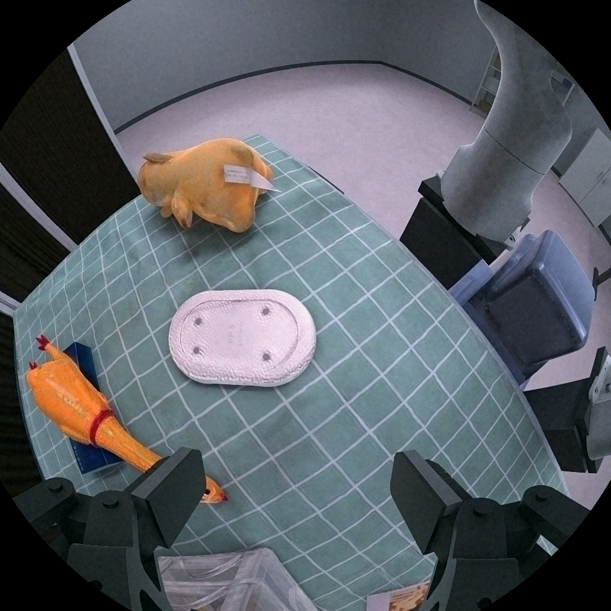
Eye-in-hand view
How far above or below the gripper's pointing line is pixel (328, 326) in the wrist camera image in metres? Reply in plain English.
Nudge it 0.057 m up.
how far to the orange rubber chicken from the fingertips
[metres] Reply in plain English.
About 0.235 m straight-line.
Depth of the yellow-orange animal toy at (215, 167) from the viewer in metres? Reply in plain English.
Somewhere near 0.221 m.
So is the yellow-orange animal toy left of the fingers, or right of them? Reply in plain English.
I'd say left.
In the end effector frame, what up/down move lines me up with pixel (385, 348) in metres? Reply in plain English.
Just 0.032 m up.
Can you see if pixel (255, 412) is left of the fingertips? Answer yes or no.
Yes.
Estimate how much forward motion is left before the fingertips come level with pixel (255, 412). [metres] Reply in plain English.
Estimated 0.152 m.
Does pixel (328, 326) lie on the left-hand or right-hand side of the gripper? Reply in plain English.
Right, that's it.
